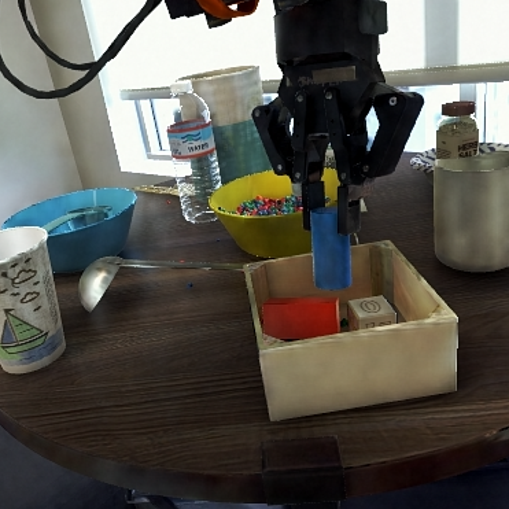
width of the blue cylinder block near (324, 266) in scene: 2.7 centimetres.
the metal ladle near (87, 294) depth from viewpoint: 52.4 centimetres.
object length the blue cylinder block near (324, 266): 6.3 centimetres.
distance camera to the paper cup near (7, 287): 42.5 centimetres.
the white mug distance to camera: 46.2 centimetres.
